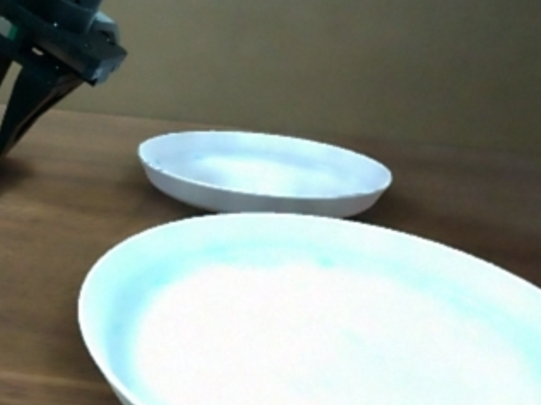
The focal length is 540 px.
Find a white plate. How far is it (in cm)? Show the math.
Pixel: (198, 170)
Edges: (143, 168), (392, 180)
Size in pixels = sqrt((392 - 143)**2 + (180 - 168)**2) = 249 px
Real size ~ 17.7 cm
Distance = focal length * real size / size in pixels = 540 * 17.7 / 249 = 38.4 cm
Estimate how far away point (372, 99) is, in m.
0.63
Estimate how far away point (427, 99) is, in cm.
62.6
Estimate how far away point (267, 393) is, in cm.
17.4
